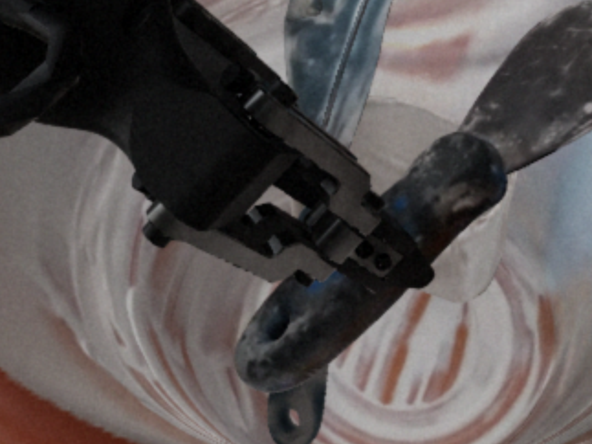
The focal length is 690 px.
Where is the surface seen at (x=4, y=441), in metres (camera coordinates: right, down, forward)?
(-0.052, 0.039, 0.130)

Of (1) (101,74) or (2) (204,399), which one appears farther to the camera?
(2) (204,399)

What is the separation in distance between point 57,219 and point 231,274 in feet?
0.41

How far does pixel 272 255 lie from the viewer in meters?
0.17

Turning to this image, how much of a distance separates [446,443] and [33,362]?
0.672 feet

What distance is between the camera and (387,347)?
0.34 meters

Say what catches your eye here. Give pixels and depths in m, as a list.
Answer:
- blue putty knife (336, 2): 0.297 m
- black handled putty knife (552, 59): 0.242 m

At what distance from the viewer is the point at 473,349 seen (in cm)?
32.9

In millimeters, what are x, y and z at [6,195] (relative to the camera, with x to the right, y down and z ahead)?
(-91, -9, 228)

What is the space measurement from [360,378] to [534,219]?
119 mm

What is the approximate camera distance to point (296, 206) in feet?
1.09

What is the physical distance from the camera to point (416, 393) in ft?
1.05

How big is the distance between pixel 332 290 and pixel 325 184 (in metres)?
0.08

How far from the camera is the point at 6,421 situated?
0.13 m

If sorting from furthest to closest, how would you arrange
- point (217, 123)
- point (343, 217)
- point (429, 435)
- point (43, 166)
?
point (429, 435), point (43, 166), point (343, 217), point (217, 123)

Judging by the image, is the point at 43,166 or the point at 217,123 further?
the point at 43,166

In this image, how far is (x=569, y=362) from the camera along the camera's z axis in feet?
0.94

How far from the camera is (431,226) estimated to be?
23.0 centimetres
